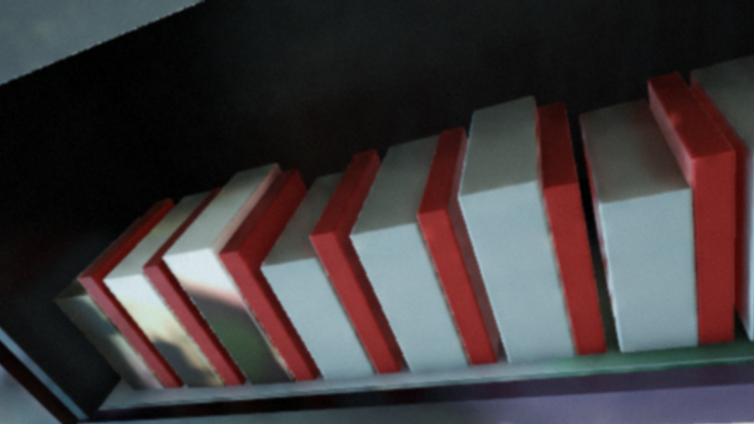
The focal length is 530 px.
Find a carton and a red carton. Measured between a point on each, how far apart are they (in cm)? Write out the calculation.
Carton: at (517, 251), depth ~ 38.9 cm
Red carton: at (702, 166), depth ~ 32.7 cm
Gap in the image plane ~ 11.1 cm
Depth gap = 38.9 - 32.7 = 6.2 cm
Total distance = sqrt(gap in the image plane**2 + depth gap**2) = sqrt(11.1**2 + 6.2**2) = 12.7 cm
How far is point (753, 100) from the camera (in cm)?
36.7
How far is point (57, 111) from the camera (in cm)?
62.9
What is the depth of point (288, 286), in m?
0.46
